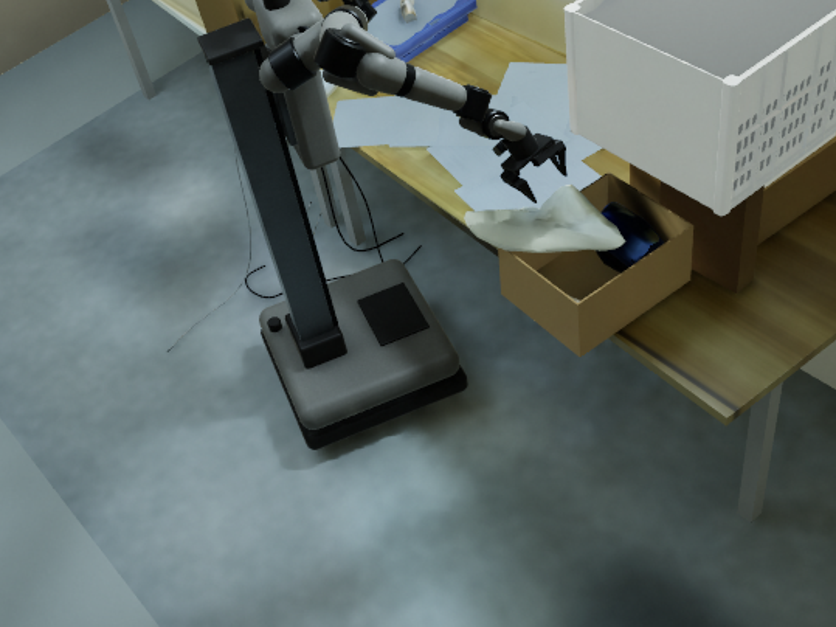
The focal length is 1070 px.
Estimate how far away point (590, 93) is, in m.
2.143
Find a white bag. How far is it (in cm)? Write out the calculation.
Pixel: (503, 227)
Edge pixels: (465, 221), (606, 217)
Apparent size = √((606 - 465)² + (221 - 217)²) = 141 px
Actual size ≈ 29.2 cm
Depth = focal length · actual size / apparent size = 1070 · 29.2 / 141 = 221.6 cm
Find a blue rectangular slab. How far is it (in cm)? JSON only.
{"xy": [469, 5], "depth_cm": 311.1}
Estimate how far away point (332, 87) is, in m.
3.041
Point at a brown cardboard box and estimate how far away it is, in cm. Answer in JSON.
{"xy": [646, 283], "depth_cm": 219.7}
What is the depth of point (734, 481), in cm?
271.7
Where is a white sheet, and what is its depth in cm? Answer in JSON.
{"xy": [537, 90], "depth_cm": 284.6}
